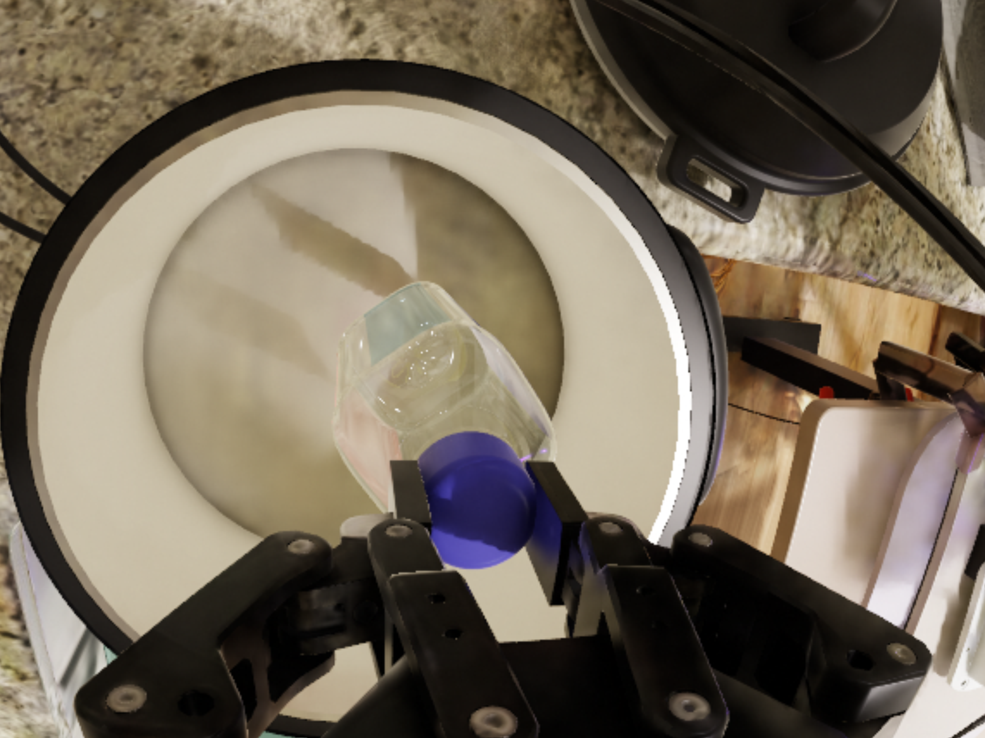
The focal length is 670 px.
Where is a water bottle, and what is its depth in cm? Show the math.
Location: (409, 361)
Edges: (336, 445), (512, 357)
Size in the image = sqrt((512 - 336)**2 + (445 - 357)**2) = 197 px
Actual size ~ 5.8 cm
Distance from the camera = focal length * actual size / size in the image = 670 * 5.8 / 197 = 19.7 cm
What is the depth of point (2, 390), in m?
0.200
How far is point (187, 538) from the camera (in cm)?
31.5
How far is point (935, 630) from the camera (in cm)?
49.2
